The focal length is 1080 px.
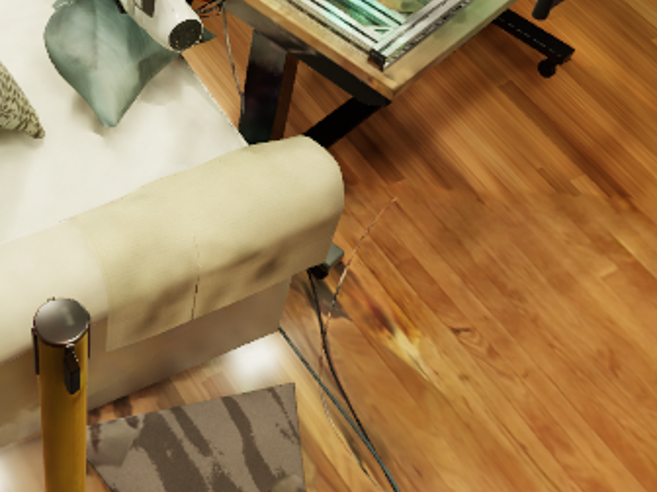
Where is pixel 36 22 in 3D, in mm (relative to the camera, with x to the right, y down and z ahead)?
(-651, -501, 2336)

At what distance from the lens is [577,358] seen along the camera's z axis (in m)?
2.663

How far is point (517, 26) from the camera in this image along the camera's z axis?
10.385 feet

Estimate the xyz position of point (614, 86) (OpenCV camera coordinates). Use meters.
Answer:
(0.828, -0.467, 3.268)

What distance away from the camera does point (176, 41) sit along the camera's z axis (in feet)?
6.218

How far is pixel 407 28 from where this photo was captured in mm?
2108

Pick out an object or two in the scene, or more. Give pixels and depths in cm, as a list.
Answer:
- beige cloth (145, 229): 184.0 cm
- flat gray square (208, 469): 227.6 cm

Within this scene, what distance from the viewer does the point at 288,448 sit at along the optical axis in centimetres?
234.8

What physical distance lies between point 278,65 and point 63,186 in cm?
51.5

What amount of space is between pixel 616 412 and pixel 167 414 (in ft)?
3.406

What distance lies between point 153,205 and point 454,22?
2.448 ft

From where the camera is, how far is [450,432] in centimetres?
247.9

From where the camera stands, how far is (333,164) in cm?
202.0

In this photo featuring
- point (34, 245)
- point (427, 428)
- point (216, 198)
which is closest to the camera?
point (34, 245)

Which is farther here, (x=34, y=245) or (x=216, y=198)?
(x=216, y=198)

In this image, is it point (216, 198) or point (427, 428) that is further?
point (427, 428)

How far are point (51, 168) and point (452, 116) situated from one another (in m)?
1.330

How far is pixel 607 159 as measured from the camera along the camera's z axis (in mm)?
3083
